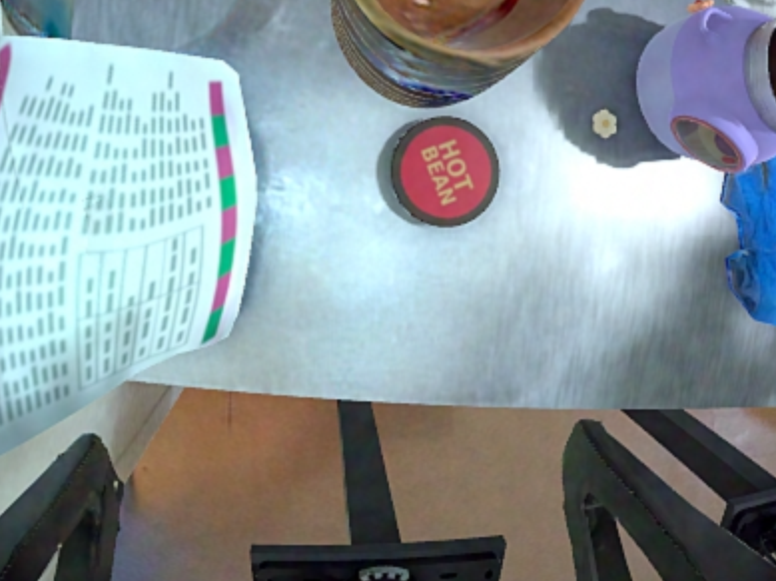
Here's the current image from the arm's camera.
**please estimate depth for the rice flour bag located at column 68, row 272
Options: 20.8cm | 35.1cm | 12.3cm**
20.8cm

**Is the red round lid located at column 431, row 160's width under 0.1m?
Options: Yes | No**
Yes

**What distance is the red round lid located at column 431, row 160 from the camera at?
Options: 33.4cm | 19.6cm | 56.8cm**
33.4cm

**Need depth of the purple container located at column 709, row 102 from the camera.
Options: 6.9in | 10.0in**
10.0in

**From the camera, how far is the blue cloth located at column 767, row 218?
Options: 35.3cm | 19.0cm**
35.3cm

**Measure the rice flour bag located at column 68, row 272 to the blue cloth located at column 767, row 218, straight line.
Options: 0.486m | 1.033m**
0.486m

